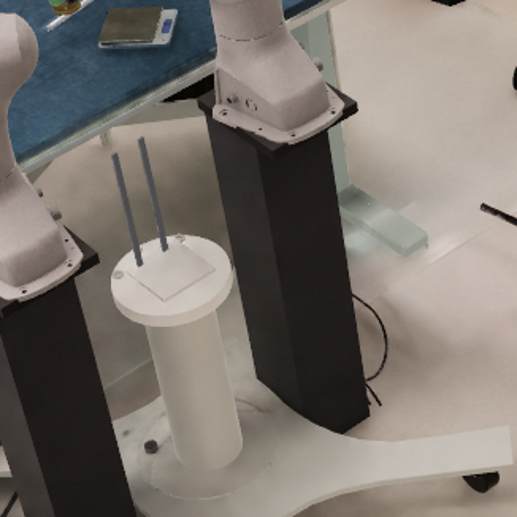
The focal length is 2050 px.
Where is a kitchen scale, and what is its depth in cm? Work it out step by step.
Position in the image: (119, 19)
Edges: (103, 27), (174, 27)
Size in the image = 174 - 103 = 71 px
True size ≈ 12.3 cm
Depth = focal length * true size / size in the image = 2050 * 12.3 / 71 = 355.1 cm
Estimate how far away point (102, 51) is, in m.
3.466
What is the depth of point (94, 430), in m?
3.306
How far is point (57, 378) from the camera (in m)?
3.200
